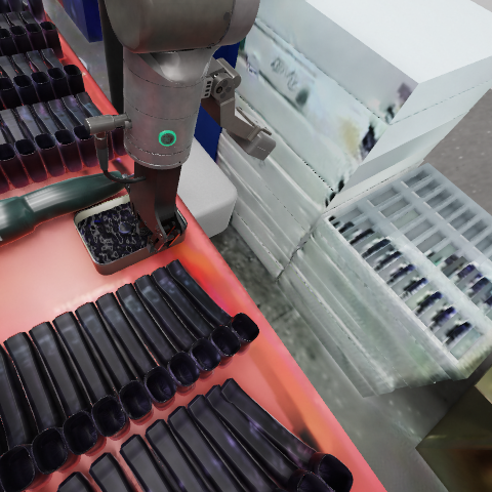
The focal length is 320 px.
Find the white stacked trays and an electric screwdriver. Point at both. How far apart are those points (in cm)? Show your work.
White stacked trays: pixel (320, 201), depth ≈ 91.5 cm
Electric screwdriver: pixel (47, 206), depth ≈ 40.2 cm
Offset in the image plane ≈ 51.7 cm
Depth offset = 91.5 − 40.2 = 51.3 cm
Total distance = √(offset in the image plane² + depth offset²) = √(51.7² + 51.3²) = 72.8 cm
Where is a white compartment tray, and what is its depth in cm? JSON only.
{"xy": [482, 229], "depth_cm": 103.1}
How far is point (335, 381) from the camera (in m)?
1.129
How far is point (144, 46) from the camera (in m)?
0.178
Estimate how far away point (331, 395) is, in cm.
110.4
